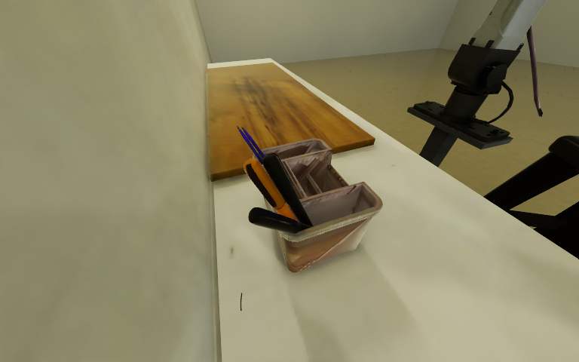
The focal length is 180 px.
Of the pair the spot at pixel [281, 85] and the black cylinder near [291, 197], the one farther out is the spot at pixel [281, 85].
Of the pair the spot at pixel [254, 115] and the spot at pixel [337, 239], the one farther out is the spot at pixel [254, 115].
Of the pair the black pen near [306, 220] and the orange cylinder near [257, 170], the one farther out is the black pen.
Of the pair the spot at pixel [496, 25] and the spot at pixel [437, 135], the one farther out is the spot at pixel [437, 135].
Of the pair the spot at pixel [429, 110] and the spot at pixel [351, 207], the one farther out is the spot at pixel [429, 110].
